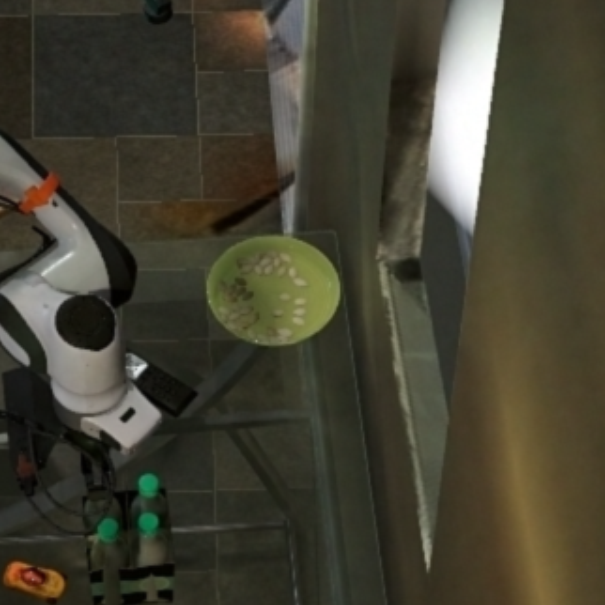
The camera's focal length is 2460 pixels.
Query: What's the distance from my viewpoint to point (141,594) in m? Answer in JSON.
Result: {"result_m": 3.14}
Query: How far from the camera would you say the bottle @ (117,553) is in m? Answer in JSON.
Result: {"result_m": 3.06}
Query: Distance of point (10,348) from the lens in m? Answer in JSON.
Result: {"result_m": 2.86}
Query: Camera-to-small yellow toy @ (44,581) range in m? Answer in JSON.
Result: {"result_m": 3.15}
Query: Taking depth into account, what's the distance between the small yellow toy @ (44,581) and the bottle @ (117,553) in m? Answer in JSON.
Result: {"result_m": 0.14}
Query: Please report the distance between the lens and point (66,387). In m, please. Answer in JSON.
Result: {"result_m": 2.82}
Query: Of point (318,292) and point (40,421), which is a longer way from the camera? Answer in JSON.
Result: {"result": "point (318,292)"}
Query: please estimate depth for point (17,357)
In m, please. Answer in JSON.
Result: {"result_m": 2.86}
